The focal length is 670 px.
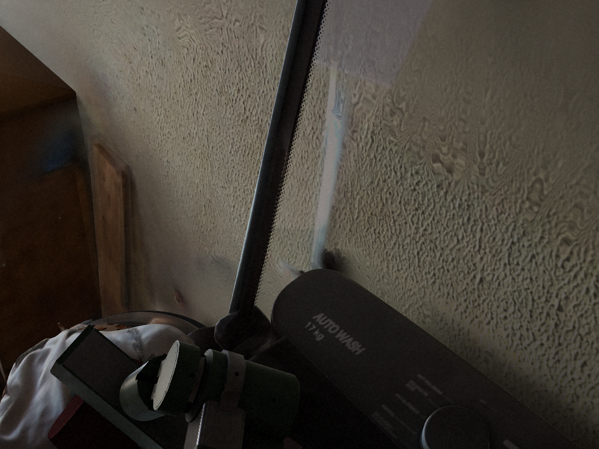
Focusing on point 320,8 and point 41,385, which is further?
point 41,385

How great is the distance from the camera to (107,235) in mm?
1775

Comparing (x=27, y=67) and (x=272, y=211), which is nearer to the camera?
(x=272, y=211)

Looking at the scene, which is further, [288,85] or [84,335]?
[288,85]

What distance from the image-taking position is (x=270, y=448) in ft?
1.575

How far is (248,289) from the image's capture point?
843 millimetres

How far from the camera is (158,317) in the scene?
1485mm

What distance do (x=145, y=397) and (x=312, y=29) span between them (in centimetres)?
39.6

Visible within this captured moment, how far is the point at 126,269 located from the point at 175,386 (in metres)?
1.337

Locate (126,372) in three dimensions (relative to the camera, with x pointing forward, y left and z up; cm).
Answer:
(60.0, 15.4, -13.2)

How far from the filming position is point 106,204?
171.1 centimetres

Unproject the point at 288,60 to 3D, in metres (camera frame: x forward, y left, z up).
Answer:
(0.711, 0.012, 0.173)

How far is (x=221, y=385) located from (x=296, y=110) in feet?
1.148

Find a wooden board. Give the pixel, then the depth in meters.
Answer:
[113, 209], 1.685 meters

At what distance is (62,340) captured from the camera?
835 millimetres

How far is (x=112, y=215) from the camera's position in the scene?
66.98 inches

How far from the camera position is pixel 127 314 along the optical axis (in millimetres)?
1494

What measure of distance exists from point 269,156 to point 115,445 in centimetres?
35.2
